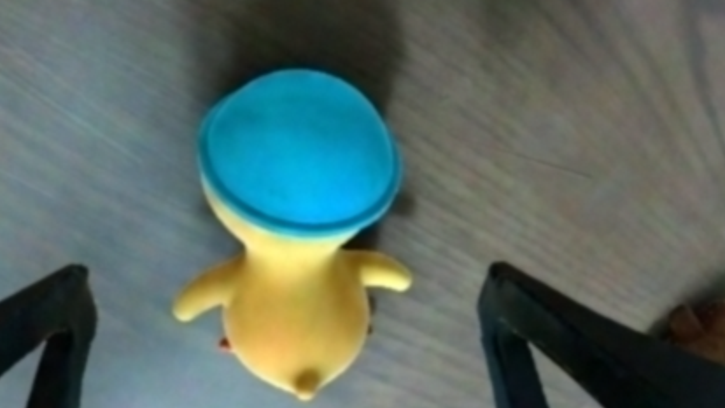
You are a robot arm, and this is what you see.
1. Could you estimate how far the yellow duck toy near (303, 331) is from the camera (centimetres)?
Approx. 12.6 centimetres
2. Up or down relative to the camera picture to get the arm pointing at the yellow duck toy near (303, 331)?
Down
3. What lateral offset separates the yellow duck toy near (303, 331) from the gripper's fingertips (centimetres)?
Right: 0.4 centimetres
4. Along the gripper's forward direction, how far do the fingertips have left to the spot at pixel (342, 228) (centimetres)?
Approx. 1.2 centimetres
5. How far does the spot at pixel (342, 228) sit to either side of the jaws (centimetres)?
Right: 1.3 centimetres
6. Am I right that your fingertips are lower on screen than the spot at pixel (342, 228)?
Yes
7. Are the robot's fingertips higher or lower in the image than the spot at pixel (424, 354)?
Higher
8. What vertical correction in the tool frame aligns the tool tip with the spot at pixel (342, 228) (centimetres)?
Up: 0.8 centimetres
